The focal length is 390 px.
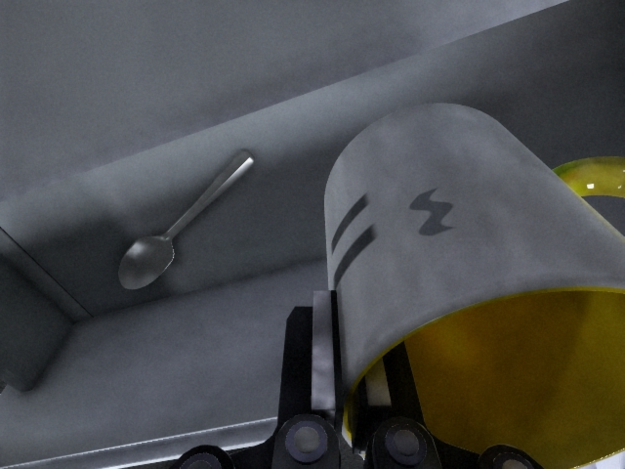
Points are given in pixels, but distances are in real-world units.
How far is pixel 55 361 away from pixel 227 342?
163 mm

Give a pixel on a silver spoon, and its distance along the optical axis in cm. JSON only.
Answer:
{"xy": [153, 263], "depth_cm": 30.1}

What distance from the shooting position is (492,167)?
100 millimetres

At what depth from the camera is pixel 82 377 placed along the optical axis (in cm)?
29.2

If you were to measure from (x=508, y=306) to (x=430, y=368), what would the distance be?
0.040 metres

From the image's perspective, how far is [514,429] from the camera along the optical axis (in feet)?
0.398

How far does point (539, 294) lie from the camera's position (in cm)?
14.0

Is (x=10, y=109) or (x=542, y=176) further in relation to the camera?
(x=542, y=176)

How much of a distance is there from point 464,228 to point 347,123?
0.171 m

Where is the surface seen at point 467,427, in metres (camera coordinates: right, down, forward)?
(0.050, 0.062, 0.125)

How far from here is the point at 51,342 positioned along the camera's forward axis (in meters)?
0.324

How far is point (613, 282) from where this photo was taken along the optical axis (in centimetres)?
6.7

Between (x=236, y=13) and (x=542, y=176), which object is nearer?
(x=236, y=13)

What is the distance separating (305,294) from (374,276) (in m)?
0.193

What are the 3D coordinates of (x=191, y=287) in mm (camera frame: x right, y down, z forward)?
(-101, 44, 325)

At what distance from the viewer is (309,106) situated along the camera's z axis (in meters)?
0.233

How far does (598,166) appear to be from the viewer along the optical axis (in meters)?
0.139

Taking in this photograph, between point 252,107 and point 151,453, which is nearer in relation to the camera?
point 252,107
